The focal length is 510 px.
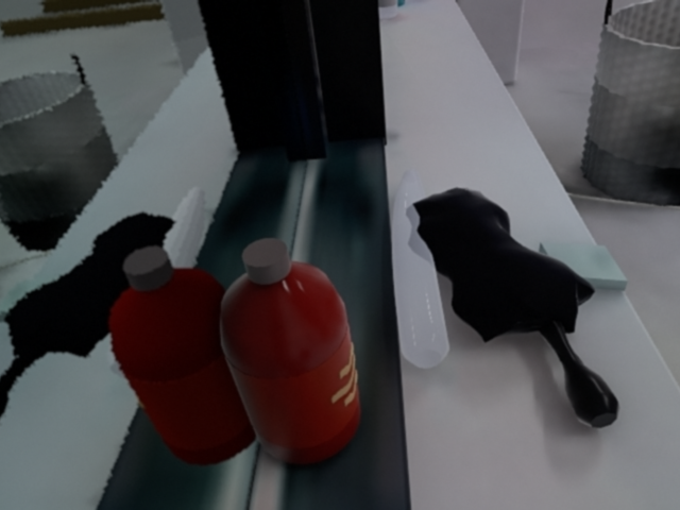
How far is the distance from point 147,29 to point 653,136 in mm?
1322

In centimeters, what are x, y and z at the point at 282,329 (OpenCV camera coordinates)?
(-4.0, 5.1, 34.5)

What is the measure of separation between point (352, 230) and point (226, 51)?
31.6 cm

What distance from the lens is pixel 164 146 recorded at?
0.300m

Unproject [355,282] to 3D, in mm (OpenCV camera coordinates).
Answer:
(18, 33, 613)

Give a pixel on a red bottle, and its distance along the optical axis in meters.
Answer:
(290, 393), 0.369 meters

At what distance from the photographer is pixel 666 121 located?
1.223 meters

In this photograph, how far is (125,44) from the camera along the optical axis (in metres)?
0.261

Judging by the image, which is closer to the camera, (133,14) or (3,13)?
(3,13)

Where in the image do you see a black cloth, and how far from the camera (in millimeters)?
[538, 293], 500 millimeters

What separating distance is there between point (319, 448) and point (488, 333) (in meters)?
0.209

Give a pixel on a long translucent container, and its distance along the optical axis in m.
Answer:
(421, 278), 0.559 m

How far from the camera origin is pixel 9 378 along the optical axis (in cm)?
16.7

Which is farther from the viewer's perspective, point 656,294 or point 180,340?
point 656,294

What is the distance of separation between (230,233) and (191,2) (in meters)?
0.174

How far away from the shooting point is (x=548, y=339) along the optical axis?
0.505 metres

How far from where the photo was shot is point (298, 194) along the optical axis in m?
0.755

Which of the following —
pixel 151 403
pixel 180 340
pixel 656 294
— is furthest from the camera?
pixel 656 294

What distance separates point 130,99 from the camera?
0.860ft

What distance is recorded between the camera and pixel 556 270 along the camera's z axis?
524mm
